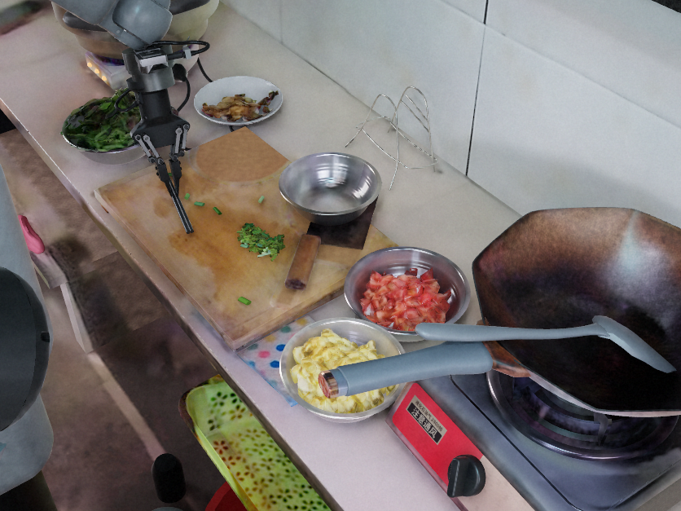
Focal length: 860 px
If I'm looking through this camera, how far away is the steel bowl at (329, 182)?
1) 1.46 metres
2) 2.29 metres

1

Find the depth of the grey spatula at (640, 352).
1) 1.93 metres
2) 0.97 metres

2

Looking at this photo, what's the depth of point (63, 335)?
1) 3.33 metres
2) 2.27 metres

2

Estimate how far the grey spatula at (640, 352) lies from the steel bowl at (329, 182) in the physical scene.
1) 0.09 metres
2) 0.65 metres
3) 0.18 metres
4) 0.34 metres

2

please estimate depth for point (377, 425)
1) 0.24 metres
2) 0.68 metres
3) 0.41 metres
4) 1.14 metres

4

